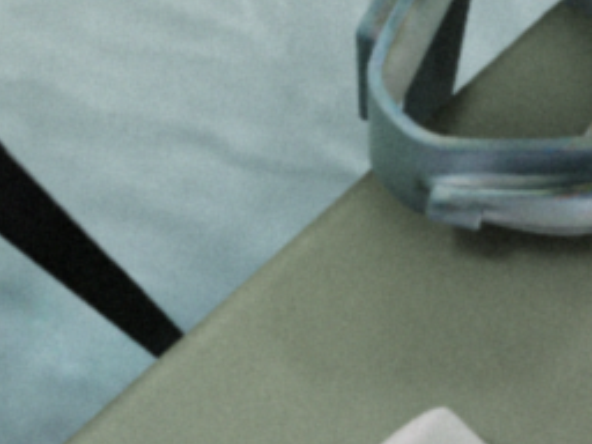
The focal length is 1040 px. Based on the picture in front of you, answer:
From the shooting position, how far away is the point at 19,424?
57.33 inches

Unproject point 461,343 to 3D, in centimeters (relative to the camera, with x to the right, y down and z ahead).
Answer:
(2.4, 1.8, 15.2)

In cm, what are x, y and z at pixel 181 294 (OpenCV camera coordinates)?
(-16.5, 10.5, 149.3)

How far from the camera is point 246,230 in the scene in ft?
4.965

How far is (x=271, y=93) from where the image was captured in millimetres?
1571

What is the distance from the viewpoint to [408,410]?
5.88 inches

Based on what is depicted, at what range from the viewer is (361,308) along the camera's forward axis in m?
0.154

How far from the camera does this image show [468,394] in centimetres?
14.9

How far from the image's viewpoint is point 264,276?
0.156 meters

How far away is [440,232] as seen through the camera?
0.156 metres

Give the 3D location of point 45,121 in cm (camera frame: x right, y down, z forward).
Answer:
(-38.5, -15.4, 158.5)

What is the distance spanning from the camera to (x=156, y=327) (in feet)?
3.877
